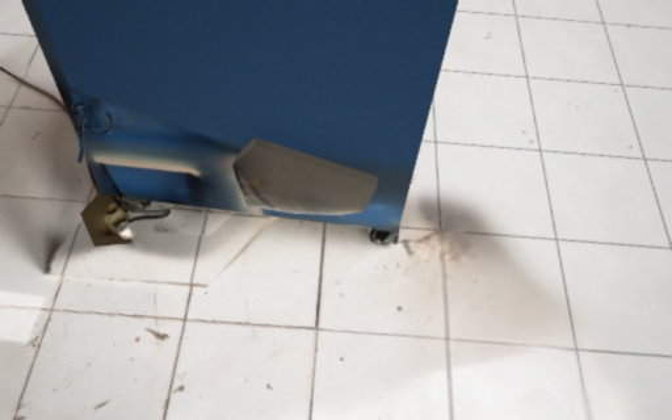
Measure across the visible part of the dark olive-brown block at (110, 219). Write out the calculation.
True size ≈ 10.2 cm
Edge pixels: (88, 229), (128, 211)
Size in the image = √((128 − 88)² + (229 − 211)²) = 44 px
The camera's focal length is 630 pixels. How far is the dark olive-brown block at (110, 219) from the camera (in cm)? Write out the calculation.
Depth = focal length × true size ÷ size in the image = 630 × 10.2 ÷ 44 = 146.0 cm
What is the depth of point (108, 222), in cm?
152.4
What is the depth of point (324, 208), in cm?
138.1
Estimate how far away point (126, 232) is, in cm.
148.5
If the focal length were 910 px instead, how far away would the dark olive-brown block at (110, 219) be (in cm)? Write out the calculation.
Depth = focal length × true size ÷ size in the image = 910 × 10.2 ÷ 44 = 211.0 cm
